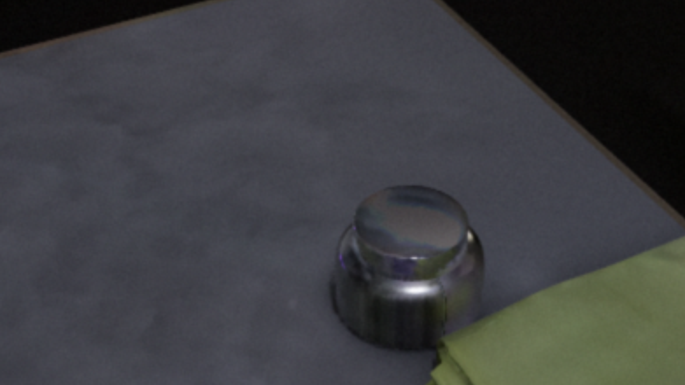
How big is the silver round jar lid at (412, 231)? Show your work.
Real span ~ 5.9 cm
Endpoints: (354, 231), (467, 231)
Span in the image = 467 - 354 = 113 px
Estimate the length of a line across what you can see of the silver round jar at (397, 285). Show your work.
Real span ~ 7.9 cm
Endpoints: (336, 285), (483, 287)
Span in the image = sqrt((483 - 336)**2 + (287 - 285)**2) = 147 px
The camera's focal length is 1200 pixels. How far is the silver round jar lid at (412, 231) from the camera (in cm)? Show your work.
Distance = focal length * real span / span in the image = 1200 * 5.9 / 113 = 62.7 cm
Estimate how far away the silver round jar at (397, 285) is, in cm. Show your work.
Distance = focal length * real span / span in the image = 1200 * 7.9 / 147 = 64.5 cm
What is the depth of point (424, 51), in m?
0.873
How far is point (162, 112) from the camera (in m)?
0.829
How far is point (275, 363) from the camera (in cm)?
64.4
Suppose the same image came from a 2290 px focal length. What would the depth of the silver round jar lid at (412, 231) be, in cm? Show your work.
Distance = focal length * real span / span in the image = 2290 * 5.9 / 113 = 119.6 cm
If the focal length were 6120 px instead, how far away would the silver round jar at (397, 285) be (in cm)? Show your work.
Distance = focal length * real span / span in the image = 6120 * 7.9 / 147 = 328.9 cm
